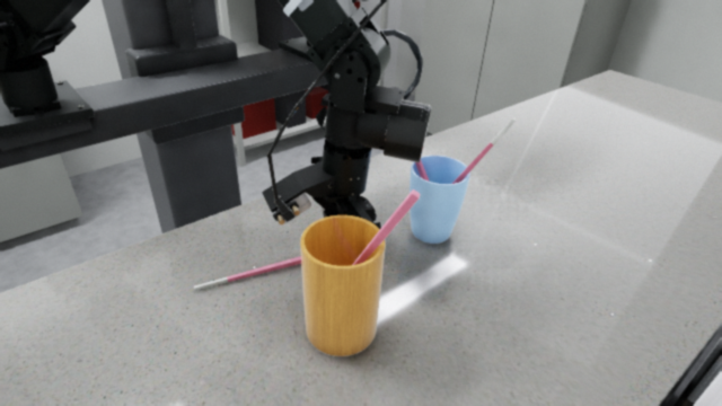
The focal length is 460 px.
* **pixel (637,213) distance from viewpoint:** 73.6 centimeters
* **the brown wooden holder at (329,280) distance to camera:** 42.7 centimeters
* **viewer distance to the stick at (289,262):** 60.1 centimeters
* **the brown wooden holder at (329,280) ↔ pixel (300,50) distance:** 58.6 centimeters
